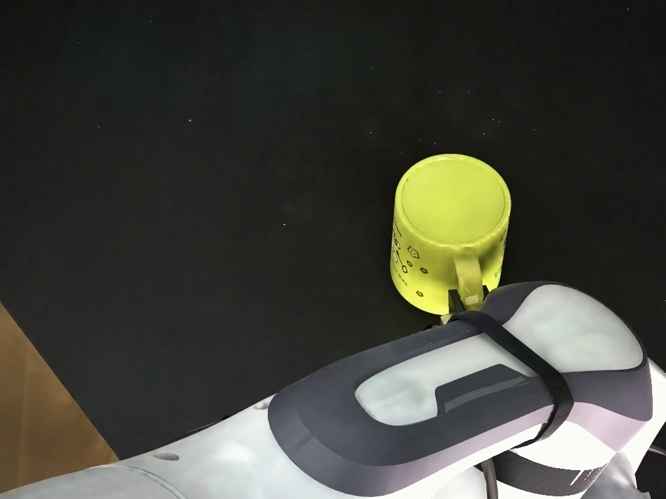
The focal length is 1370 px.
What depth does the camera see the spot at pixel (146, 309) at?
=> Approximately 106 cm
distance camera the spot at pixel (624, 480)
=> Approximately 75 cm
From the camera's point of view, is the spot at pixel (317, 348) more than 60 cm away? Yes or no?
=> Yes
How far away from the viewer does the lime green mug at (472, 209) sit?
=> Approximately 98 cm
